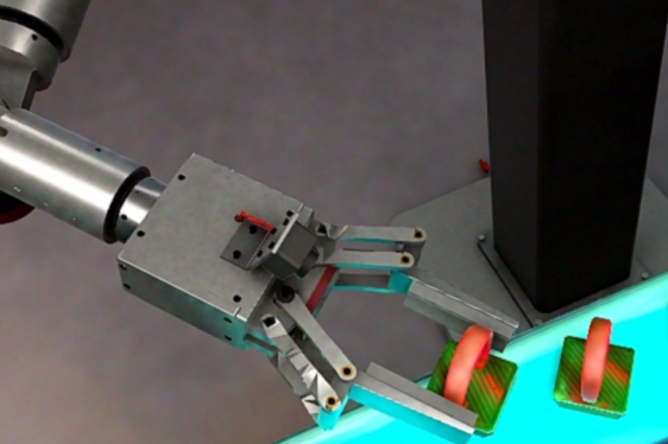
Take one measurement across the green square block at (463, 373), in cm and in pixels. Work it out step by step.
Physical size ~ 4.2 cm
Opposite edges: (437, 362), (509, 393)
Apparent size = sqrt((509 - 437)**2 + (393 - 362)**2) = 78 px
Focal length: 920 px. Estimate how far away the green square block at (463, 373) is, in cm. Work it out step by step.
Distance = focal length * physical size / apparent size = 920 * 4.2 / 78 = 49.5 cm
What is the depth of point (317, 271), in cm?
51.1
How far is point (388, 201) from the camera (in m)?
1.634
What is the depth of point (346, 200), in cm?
165.4
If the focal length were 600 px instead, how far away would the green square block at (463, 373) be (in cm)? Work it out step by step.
Distance = focal length * physical size / apparent size = 600 * 4.2 / 78 = 32.3 cm
